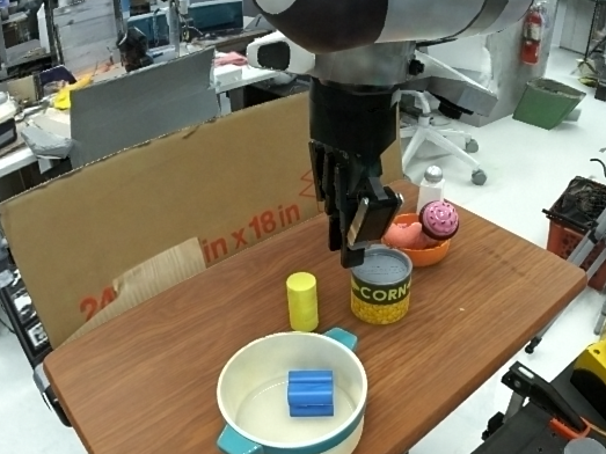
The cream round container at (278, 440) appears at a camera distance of 44 cm.
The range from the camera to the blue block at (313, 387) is 45 cm.
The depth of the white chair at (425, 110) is 212 cm.
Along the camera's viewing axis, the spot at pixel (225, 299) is 62 cm out.
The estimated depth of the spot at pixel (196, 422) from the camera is 47 cm.
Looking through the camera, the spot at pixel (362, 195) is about 42 cm away.
